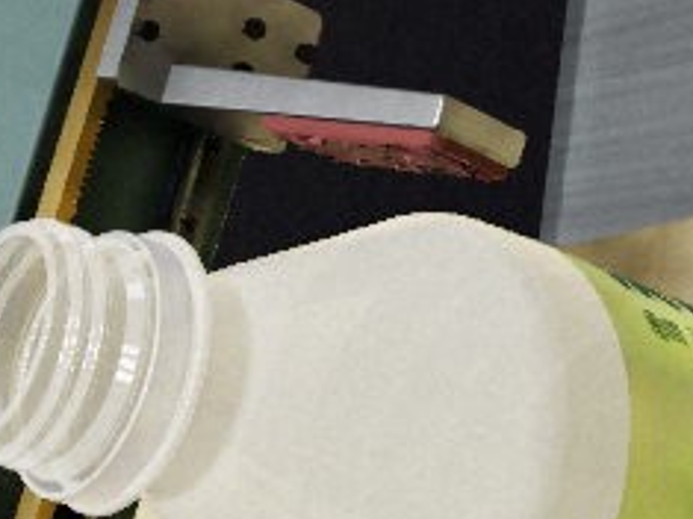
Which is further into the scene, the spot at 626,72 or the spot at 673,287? the spot at 626,72
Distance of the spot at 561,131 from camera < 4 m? yes
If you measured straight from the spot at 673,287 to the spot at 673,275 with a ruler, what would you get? 0.003 m
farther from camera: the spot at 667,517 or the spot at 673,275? the spot at 673,275
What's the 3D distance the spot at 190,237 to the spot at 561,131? 1.349 m
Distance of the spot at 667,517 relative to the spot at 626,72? 1.424 m
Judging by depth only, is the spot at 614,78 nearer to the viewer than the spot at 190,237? no
